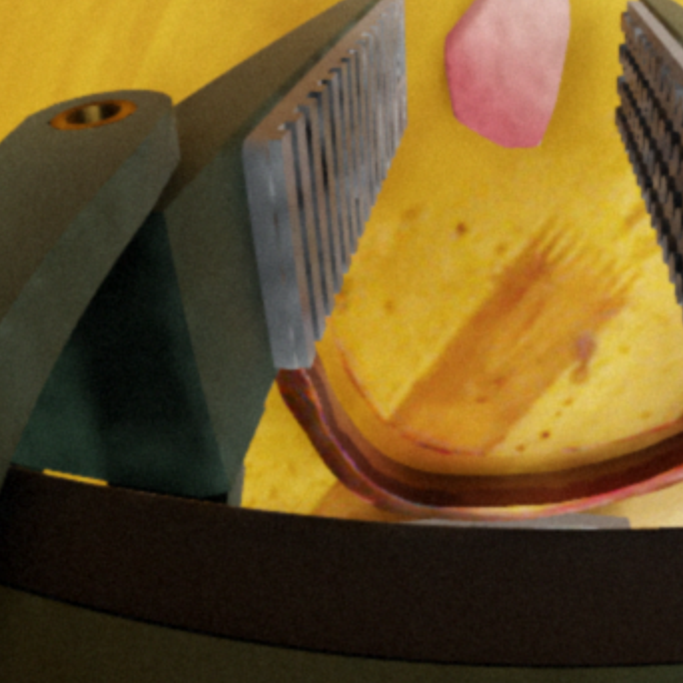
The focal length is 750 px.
> Between point (x=44, y=342) and the brown strap seen at (x=530, y=502), which is at greater depth?
the brown strap seen at (x=530, y=502)
> Point (x=130, y=496) — depth?
approximately 2.5 cm
> What is the distance between the camera and point (x=654, y=62)?
approximately 7.6 cm
> Please compute the straight-line distance between point (x=44, y=342) and the brown strap seen at (x=530, y=502).
approximately 18.2 cm
> quick check: point (x=448, y=644) or point (x=496, y=138) closer to cam?
point (x=448, y=644)
